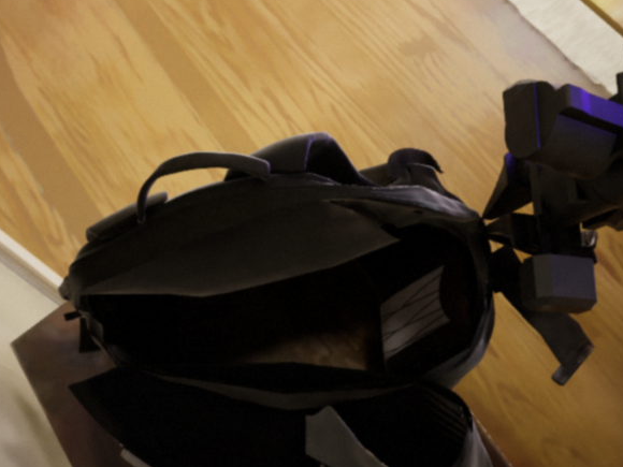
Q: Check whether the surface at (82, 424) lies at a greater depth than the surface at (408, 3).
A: No.
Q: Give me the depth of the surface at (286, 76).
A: 2.39 m from the camera.
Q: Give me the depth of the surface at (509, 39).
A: 2.25 m, roughly.
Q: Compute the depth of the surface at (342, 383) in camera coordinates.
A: Roughly 1.06 m from the viewpoint.
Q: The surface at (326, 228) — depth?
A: It's roughly 0.98 m from the lens.
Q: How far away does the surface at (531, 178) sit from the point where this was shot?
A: I'd estimate 1.01 m.
